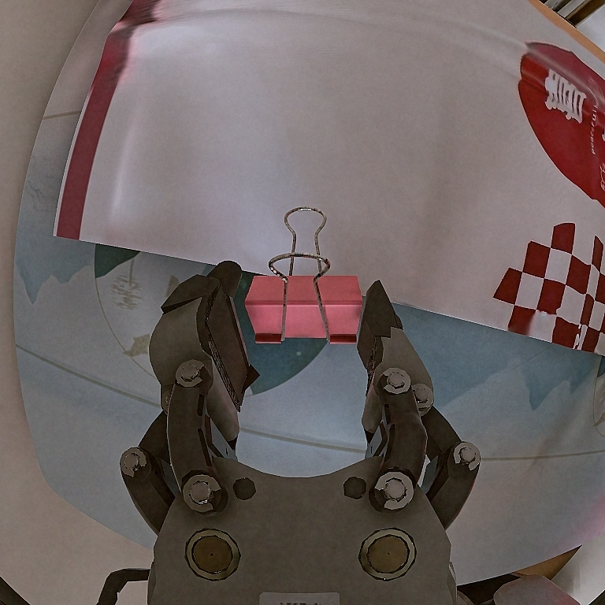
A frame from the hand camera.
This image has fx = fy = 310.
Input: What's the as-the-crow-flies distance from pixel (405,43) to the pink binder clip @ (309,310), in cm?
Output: 26.8 centimetres.
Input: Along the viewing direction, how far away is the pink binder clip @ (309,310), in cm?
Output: 12.6 centimetres.
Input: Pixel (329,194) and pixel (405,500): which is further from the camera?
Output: Pixel (329,194).
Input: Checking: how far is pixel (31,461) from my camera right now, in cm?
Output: 30.4 centimetres.
